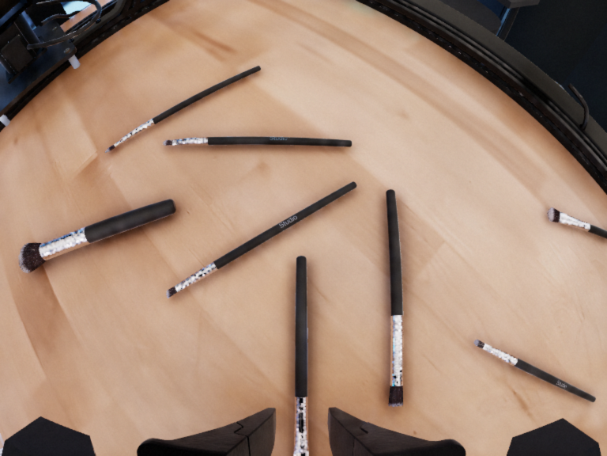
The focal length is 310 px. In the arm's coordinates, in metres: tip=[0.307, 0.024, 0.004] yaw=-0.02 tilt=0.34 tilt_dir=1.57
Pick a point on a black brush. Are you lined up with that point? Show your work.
Black brush: at (303, 342)
Going straight down, the gripper lands at: (301, 405)
Offset right in the image ≈ 0.000 m
Offset up in the image ≈ 0.037 m
Image right, in the arm's axes = (cos(yaw), sin(yaw)) = (cos(-0.02), sin(-0.02)) = (1.000, -0.020)
Image up, in the arm's axes = (-sin(yaw), cos(yaw)) = (0.020, 1.000)
Move = offset right × image right + offset up × image up = 0.000 × (1.000, -0.020) + 0.037 × (0.020, 1.000) = (0.001, 0.037) m
New position = tip + move = (0.307, 0.024) + (0.001, 0.037) = (0.308, 0.061) m
Length of the move = √(0.001² + 0.037²) = 0.037 m
Lined up (within 0.02 m)? 0.037 ≥ 0.02, so no
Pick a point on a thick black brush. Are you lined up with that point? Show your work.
Thick black brush: at (81, 237)
Going straight down, the gripper lands at: (301, 405)
Offset right in the image ≈ -0.157 m
Offset up in the image ≈ 0.096 m
Image right, in the arm's axes = (cos(yaw), sin(yaw)) = (cos(-0.02), sin(-0.02)) = (1.000, -0.020)
Image up, in the arm's axes = (-sin(yaw), cos(yaw)) = (0.020, 1.000)
Move = offset right × image right + offset up × image up = -0.157 × (1.000, -0.020) + 0.096 × (0.020, 1.000) = (-0.155, 0.099) m
New position = tip + move = (0.307, 0.024) + (-0.155, 0.099) = (0.152, 0.123) m
Length of the move = √((-0.155)² + 0.099²) = 0.184 m
Lined up (within 0.02 m)? 0.184 ≥ 0.02, so no
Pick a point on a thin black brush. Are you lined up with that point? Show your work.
Thin black brush: at (343, 191)
Going straight down, the gripper lands at: (301, 405)
Offset right in the image ≈ 0.026 m
Offset up in the image ≈ 0.132 m
Image right, in the arm's axes = (cos(yaw), sin(yaw)) = (cos(-0.02), sin(-0.02)) = (1.000, -0.020)
Image up, in the arm's axes = (-sin(yaw), cos(yaw)) = (0.020, 1.000)
Move = offset right × image right + offset up × image up = 0.026 × (1.000, -0.020) + 0.132 × (0.020, 1.000) = (0.029, 0.131) m
New position = tip + move = (0.307, 0.024) + (0.029, 0.131) = (0.336, 0.155) m
Length of the move = √(0.029² + 0.131²) = 0.134 m
Lined up (within 0.02 m)? 0.134 ≥ 0.02, so no
